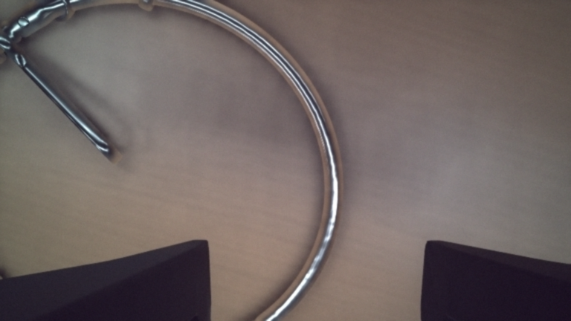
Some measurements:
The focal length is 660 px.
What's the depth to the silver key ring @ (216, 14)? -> 133 millimeters
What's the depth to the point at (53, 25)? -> 139 millimeters
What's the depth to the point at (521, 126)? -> 144 millimeters
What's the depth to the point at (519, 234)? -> 152 millimeters
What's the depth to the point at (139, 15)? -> 138 millimeters
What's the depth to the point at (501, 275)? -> 73 millimeters
